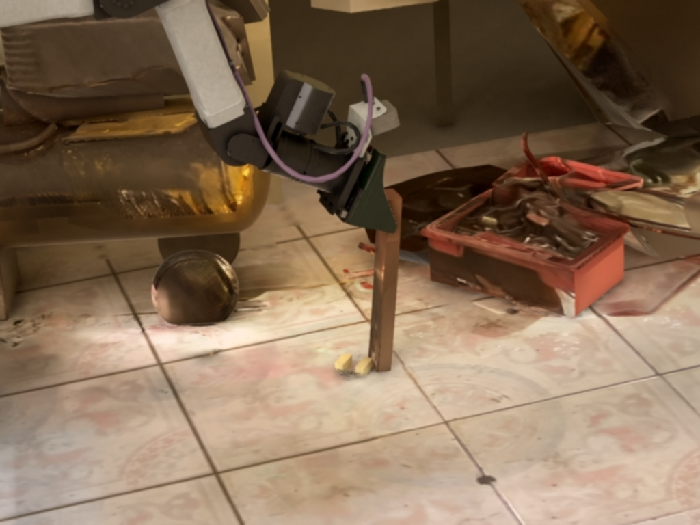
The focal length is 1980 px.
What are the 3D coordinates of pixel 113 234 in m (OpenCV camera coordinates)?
(-0.335, -0.040, 2.817)

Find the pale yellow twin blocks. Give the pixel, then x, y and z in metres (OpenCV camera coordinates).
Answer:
(342, 366), at (-0.010, 0.139, 2.658)

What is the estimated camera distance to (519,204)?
2.895 m

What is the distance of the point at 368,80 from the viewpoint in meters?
2.465

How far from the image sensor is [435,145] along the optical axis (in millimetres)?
3351

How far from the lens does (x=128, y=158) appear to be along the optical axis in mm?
2763

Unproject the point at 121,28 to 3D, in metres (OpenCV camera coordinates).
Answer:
(-0.310, -0.318, 2.691)

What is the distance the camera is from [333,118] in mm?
2529

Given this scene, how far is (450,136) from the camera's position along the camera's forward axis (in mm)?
3385

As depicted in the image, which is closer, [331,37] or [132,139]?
[132,139]

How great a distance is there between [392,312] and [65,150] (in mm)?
523

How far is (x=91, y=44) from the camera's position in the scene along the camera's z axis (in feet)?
8.878

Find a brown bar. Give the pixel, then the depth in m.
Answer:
(391, 267), 2.600 m

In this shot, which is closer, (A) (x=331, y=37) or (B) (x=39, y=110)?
(B) (x=39, y=110)

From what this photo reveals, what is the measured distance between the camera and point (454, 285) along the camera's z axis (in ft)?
9.407

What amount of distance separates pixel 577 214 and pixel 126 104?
2.188ft

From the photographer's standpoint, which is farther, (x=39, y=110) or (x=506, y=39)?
(x=506, y=39)

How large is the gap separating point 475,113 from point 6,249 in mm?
961

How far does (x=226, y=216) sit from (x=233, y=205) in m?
0.023
